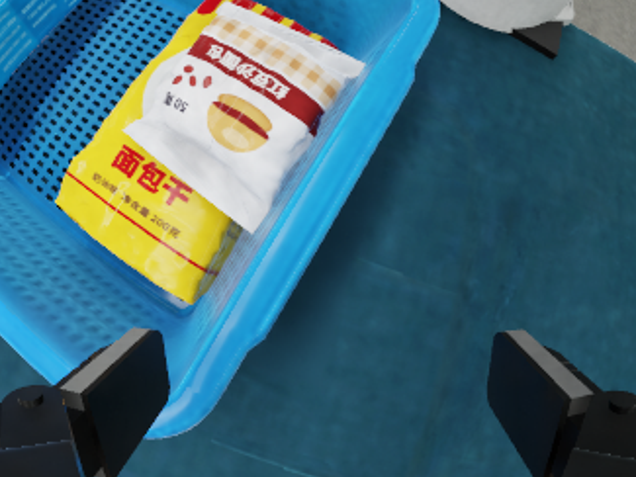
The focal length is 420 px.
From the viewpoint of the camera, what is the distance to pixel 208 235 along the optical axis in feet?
0.672

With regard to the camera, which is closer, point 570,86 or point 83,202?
point 83,202

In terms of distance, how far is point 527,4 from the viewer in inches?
10.39

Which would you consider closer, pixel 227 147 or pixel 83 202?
pixel 227 147

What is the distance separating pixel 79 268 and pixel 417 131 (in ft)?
0.785

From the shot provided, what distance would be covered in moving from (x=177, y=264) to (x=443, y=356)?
0.574 ft

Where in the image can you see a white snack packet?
(265, 116)

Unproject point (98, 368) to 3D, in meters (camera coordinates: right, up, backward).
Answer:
(-0.045, -0.028, -0.076)

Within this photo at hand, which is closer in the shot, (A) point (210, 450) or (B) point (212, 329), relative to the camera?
(B) point (212, 329)

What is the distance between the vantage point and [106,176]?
20.3cm

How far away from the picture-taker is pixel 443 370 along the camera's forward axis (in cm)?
25.8

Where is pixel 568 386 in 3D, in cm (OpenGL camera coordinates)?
(4.6, -2.9, -6.6)

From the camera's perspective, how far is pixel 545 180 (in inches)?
11.05

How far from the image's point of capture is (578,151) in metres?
0.286

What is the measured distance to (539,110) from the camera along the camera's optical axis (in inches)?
11.36

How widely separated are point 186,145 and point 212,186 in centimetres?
2.6

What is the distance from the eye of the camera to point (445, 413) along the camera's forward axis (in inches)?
10.01

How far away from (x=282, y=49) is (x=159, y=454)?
0.843 feet
